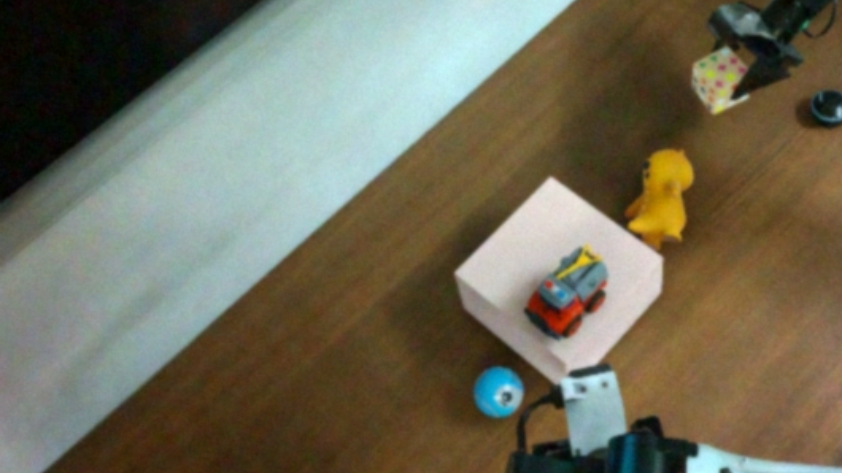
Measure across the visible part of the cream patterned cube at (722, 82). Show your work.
True size: about 7.4 cm
Opposite edges: (709, 55), (733, 104)
Apparent size = sqrt((733 - 709)^2 + (104 - 55)^2) = 55 px
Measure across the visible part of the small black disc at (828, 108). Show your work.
True size: about 5.5 cm
Opposite edges: (823, 126), (835, 90)
Apparent size = sqrt((835 - 823)^2 + (126 - 90)^2) = 38 px
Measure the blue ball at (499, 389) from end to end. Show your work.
True size: about 5.9 cm
Opposite edges: (480, 409), (515, 374)
Apparent size = sqrt((515 - 480)^2 + (409 - 374)^2) = 49 px
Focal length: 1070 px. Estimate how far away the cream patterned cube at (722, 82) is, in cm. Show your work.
Distance = focal length * true size / apparent size = 1070 * 7.4 / 55 = 144.0 cm
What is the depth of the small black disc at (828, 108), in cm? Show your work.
Distance = focal length * true size / apparent size = 1070 * 5.5 / 38 = 154.9 cm
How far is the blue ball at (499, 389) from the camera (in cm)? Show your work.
Distance = focal length * true size / apparent size = 1070 * 5.9 / 49 = 128.8 cm
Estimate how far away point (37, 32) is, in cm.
101.0
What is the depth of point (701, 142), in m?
1.516
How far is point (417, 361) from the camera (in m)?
1.381
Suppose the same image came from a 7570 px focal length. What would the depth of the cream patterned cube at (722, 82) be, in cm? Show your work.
Distance = focal length * true size / apparent size = 7570 * 7.4 / 55 = 1018.5 cm
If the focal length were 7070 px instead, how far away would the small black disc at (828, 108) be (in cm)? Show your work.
Distance = focal length * true size / apparent size = 7070 * 5.5 / 38 = 1023.3 cm
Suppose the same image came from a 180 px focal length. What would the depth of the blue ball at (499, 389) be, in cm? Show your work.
Distance = focal length * true size / apparent size = 180 * 5.9 / 49 = 21.7 cm
